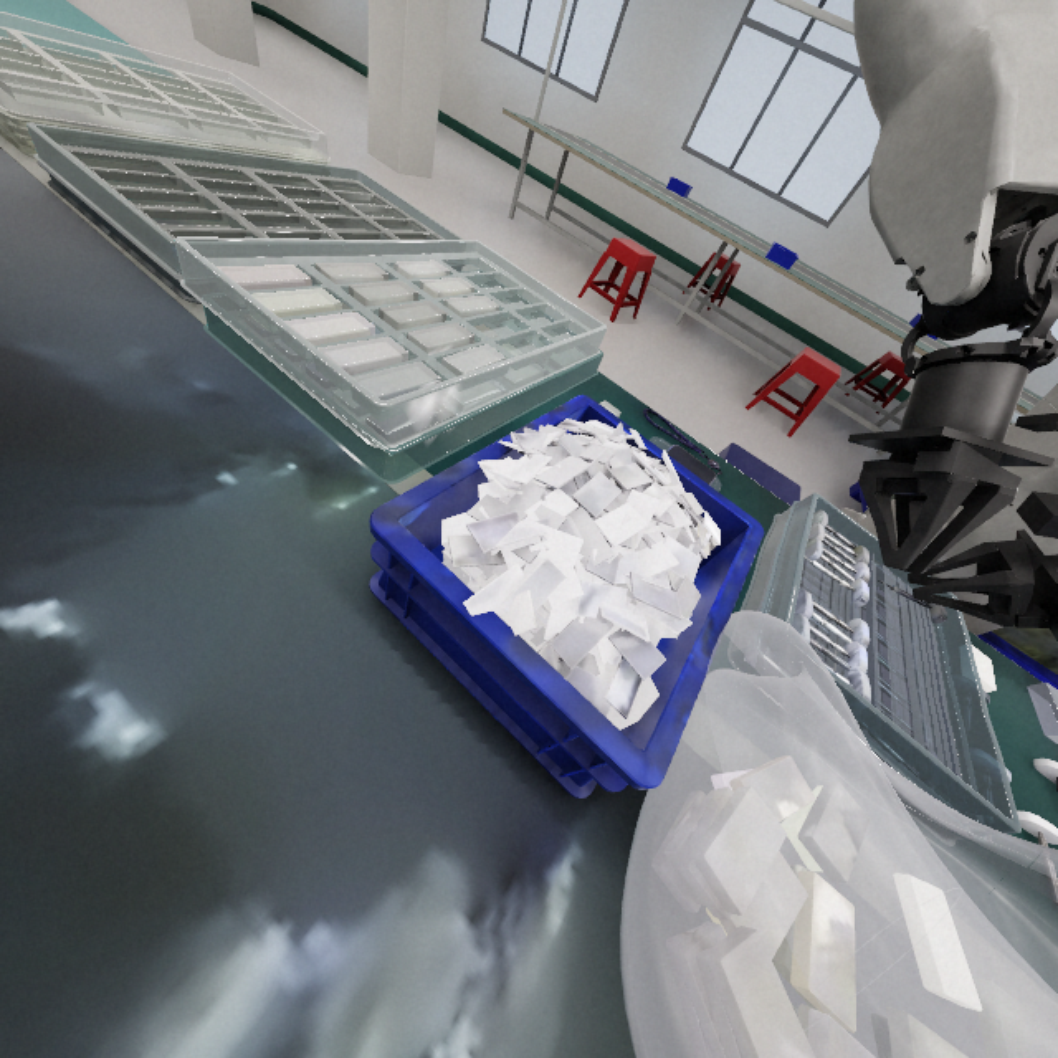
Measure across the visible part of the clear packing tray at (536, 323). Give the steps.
Real size ≈ 43.9 cm
Opposite edges: (248, 342), (600, 346)
Size in the image = sqrt((600 - 248)^2 + (346 - 342)^2) = 352 px
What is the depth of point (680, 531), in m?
0.291
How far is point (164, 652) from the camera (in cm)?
22.4
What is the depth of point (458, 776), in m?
0.235
